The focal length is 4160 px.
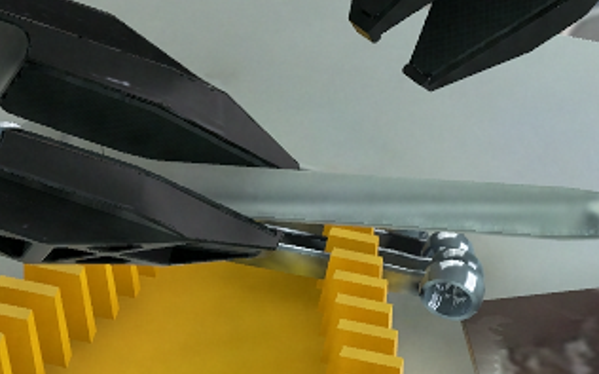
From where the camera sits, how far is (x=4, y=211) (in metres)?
0.70

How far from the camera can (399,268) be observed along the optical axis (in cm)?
86.9

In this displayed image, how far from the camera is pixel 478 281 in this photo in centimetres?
86.6

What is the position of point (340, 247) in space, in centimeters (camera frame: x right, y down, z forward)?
(0.9, 1.3, 87.4)

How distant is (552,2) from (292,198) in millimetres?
56

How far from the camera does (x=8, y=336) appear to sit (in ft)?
2.78

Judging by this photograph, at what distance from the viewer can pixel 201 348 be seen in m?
0.87

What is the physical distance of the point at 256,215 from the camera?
0.71 m

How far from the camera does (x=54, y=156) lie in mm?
699

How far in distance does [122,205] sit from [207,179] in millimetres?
27

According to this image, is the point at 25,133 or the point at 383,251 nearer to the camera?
the point at 25,133

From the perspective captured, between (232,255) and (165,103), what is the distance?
0.105 ft

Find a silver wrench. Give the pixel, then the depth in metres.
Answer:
[374,192], 0.704 metres

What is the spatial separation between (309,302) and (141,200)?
0.18 metres

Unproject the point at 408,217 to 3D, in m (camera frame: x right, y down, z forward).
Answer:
(0.018, 0.005, 0.699)

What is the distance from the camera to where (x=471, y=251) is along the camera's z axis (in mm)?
878
